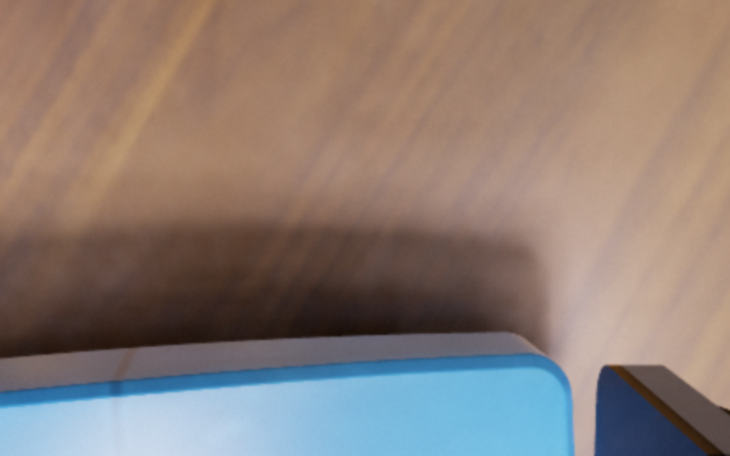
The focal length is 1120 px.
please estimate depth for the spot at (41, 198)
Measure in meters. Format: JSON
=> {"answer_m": 0.241}
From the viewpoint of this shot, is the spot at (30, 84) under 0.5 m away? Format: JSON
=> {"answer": true}
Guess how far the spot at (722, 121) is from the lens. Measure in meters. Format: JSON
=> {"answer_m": 0.248}
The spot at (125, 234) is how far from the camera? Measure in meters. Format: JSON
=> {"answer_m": 0.242}
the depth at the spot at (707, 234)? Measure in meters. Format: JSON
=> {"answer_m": 0.250}
